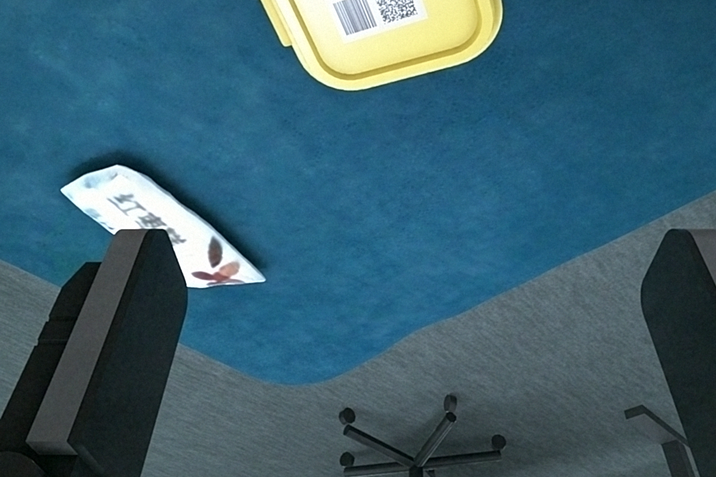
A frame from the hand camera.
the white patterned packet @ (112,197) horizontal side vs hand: left
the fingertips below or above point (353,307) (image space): above
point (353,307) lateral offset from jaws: left 3.0 cm
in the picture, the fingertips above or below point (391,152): below
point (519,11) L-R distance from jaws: right 5.4 cm
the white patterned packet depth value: 32.9 cm
